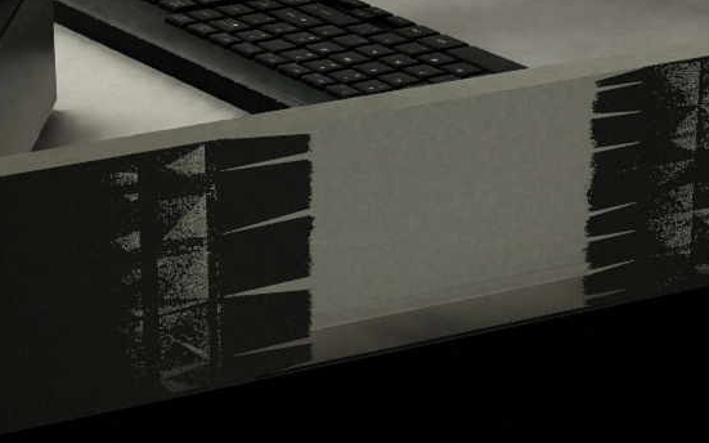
nearest pick (the surface at x=16, y=177, the surface at x=453, y=36) = surface at x=16, y=177
nearest pick (the surface at x=596, y=384, the surface at x=173, y=267) = surface at x=173, y=267
nearest pick (the surface at x=321, y=434, the surface at x=418, y=220) = surface at x=418, y=220
